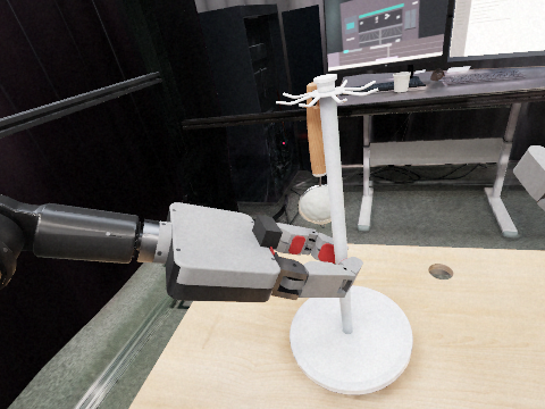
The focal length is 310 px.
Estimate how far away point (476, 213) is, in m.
1.82
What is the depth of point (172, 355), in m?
0.60
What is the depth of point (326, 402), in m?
0.49
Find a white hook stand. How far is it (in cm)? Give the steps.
Location: (362, 345)
Endpoints: (294, 358), (409, 325)
Size in the image = √((409 - 294)² + (358 - 325)²) = 120 px
Real size ≈ 20.3 cm
Distance = focal length · real size / size in the image = 310 · 20.3 / 120 = 52.4 cm
